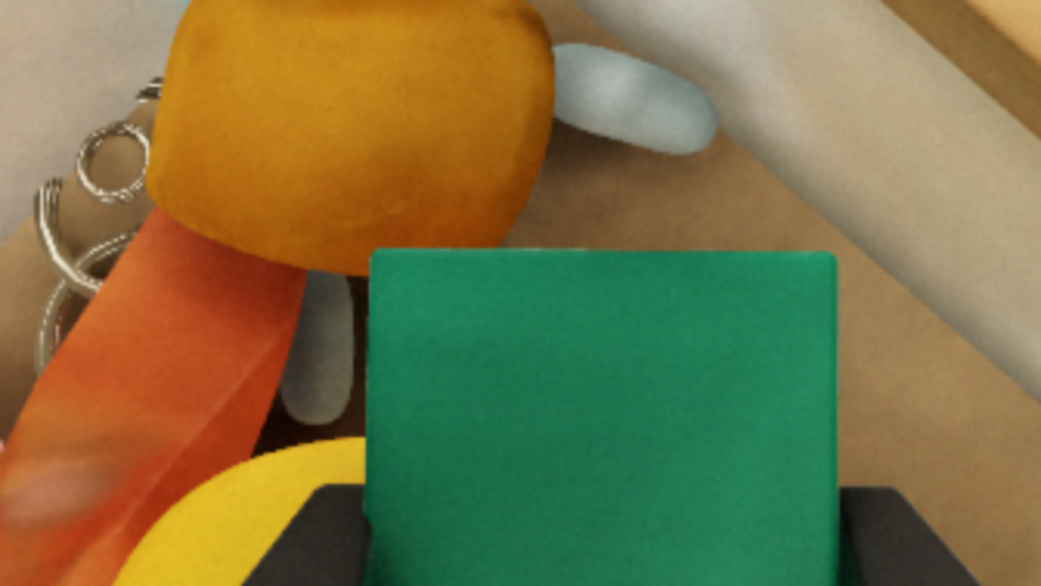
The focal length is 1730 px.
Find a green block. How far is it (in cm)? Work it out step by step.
Pixel: (652, 413)
Edges: (365, 487), (838, 493)
Size in pixels = sqrt((838 - 365)**2 + (493 - 487)**2) = 473 px
Physical size ~ 2.9 cm
Distance = focal length * physical size / size in pixels = 1730 * 2.9 / 473 = 10.6 cm
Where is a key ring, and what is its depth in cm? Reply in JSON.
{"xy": [51, 209], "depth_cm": 21.2}
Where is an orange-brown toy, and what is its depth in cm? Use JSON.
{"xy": [298, 69], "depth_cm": 17.0}
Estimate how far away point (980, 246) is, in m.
0.160
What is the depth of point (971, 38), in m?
0.114
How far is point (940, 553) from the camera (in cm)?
10.3
